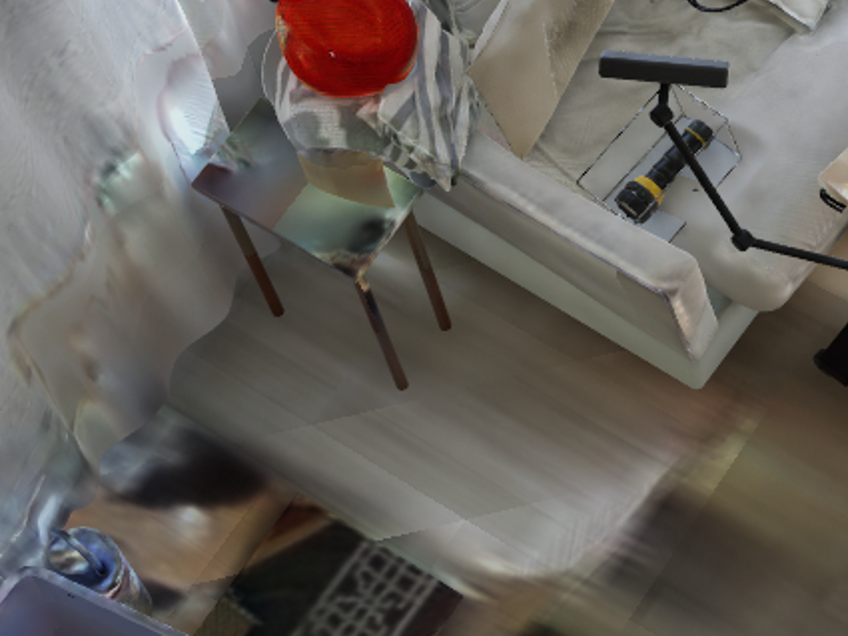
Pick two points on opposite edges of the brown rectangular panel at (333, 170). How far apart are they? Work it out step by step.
True size: about 14.9 cm
Endpoints: (301, 162), (388, 184)
Size in the image = sqrt((388 - 301)^2 + (184 - 162)^2) = 90 px
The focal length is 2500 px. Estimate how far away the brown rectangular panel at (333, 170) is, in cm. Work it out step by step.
Distance from the camera = focal length * true size / size in the image = 2500 * 14.9 / 90 = 413.9 cm
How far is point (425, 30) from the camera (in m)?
4.128
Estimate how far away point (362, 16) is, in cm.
405.7
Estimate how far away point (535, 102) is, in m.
4.227
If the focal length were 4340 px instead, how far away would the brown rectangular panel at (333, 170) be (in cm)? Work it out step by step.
Distance from the camera = focal length * true size / size in the image = 4340 * 14.9 / 90 = 718.5 cm
